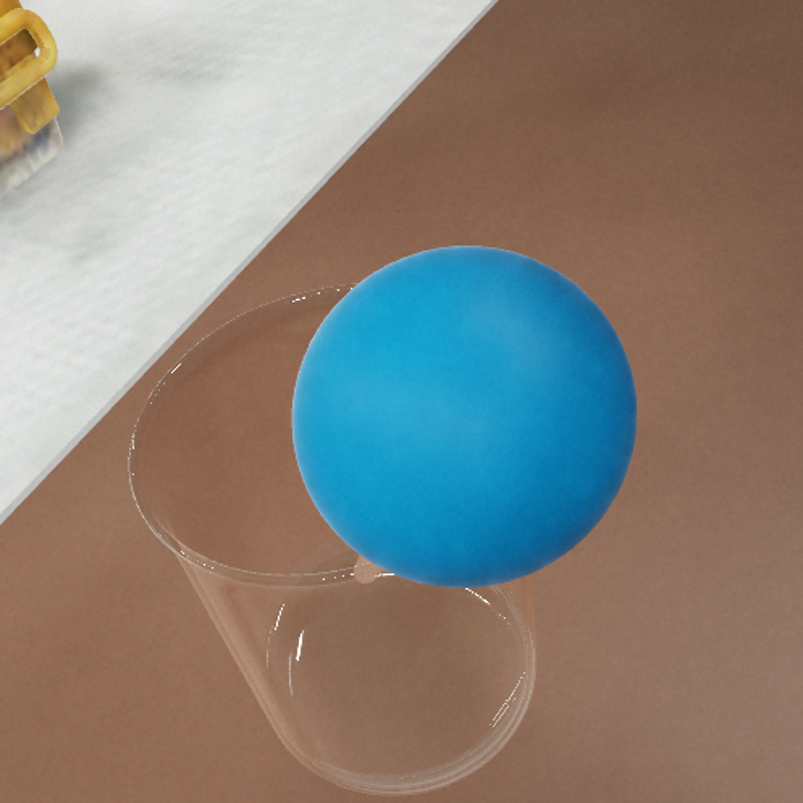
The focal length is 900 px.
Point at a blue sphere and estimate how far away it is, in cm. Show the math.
Pixel: (462, 459)
Edges: (292, 416), (636, 416)
Size in pixels = 636 − 292 = 344 px
Physical size ≈ 3.2 cm
Depth = focal length × physical size / size in pixels = 900 × 3.2 / 344 = 8.4 cm
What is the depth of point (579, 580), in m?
0.302
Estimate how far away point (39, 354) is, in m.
0.465
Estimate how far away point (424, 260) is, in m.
0.084
